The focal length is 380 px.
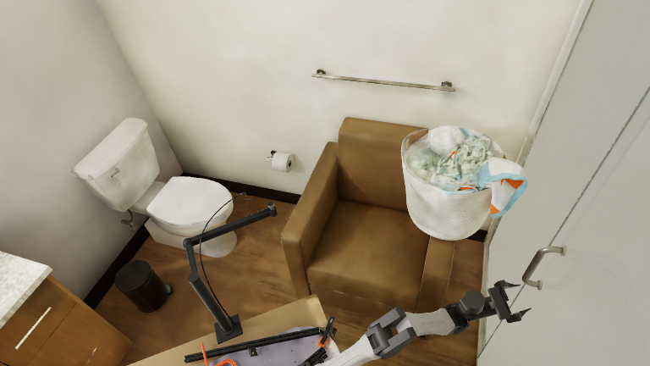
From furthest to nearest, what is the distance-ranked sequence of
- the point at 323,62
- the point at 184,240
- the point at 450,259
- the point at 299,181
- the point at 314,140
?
the point at 299,181 > the point at 314,140 > the point at 323,62 > the point at 450,259 > the point at 184,240

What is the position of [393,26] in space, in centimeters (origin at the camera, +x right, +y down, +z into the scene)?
(29.5, -67.5, 163.3)

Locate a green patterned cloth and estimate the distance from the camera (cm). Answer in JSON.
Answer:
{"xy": [476, 150], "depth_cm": 154.8}

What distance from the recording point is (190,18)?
192.4cm

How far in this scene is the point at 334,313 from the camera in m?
2.230

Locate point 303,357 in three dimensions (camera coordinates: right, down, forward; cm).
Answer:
(-7.5, 60.7, 131.1)

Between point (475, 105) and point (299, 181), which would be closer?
point (475, 105)

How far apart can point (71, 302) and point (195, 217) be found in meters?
0.721

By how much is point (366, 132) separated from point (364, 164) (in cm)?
17.6

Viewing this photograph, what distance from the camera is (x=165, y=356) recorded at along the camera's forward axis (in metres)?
1.366

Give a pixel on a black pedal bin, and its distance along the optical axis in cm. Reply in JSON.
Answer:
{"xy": [139, 285], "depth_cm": 213.8}

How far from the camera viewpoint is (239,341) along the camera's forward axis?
4.530ft

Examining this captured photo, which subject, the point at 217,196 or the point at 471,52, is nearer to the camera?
the point at 471,52

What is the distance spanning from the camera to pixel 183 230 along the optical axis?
2.274 meters

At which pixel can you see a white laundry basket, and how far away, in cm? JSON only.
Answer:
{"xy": [423, 207], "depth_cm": 158.3}

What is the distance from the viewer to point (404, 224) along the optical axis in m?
2.034

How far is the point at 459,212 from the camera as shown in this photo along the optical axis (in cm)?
149.2

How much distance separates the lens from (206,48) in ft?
6.671

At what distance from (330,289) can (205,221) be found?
2.753 feet

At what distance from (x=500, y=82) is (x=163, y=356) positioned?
1.753 meters
